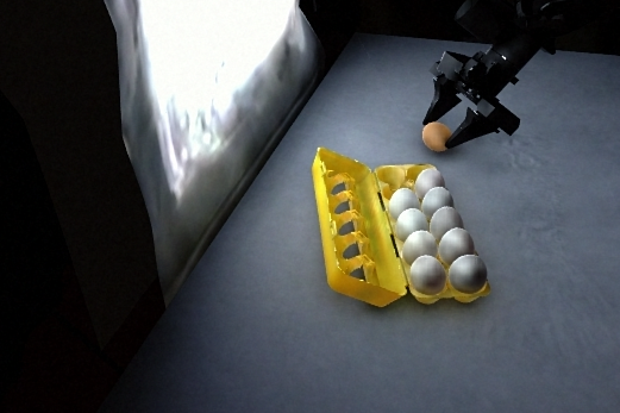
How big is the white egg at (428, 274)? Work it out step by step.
True size ≈ 4.6 cm
Edge pixels: (428, 255), (428, 295)
Apparent size = 295 - 255 = 40 px
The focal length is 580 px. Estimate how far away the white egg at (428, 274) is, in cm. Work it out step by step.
Distance = focal length · true size / apparent size = 580 · 4.6 / 40 = 66.7 cm
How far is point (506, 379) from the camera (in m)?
0.602
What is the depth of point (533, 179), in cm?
87.3
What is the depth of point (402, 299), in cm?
70.0
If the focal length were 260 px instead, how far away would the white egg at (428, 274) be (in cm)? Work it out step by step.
Distance = focal length · true size / apparent size = 260 · 4.6 / 40 = 29.9 cm
